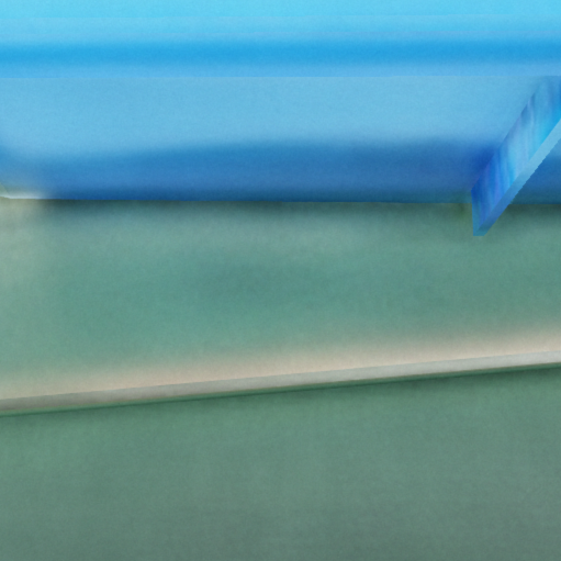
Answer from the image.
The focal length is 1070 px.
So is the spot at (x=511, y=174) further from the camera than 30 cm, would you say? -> Nope.
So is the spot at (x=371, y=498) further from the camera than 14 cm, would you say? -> Yep.
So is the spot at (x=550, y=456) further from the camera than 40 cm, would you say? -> Nope.
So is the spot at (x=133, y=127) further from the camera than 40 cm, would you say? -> Nope.
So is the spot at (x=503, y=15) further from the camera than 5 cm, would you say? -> Yep.
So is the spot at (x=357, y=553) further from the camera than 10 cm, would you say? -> Yep.
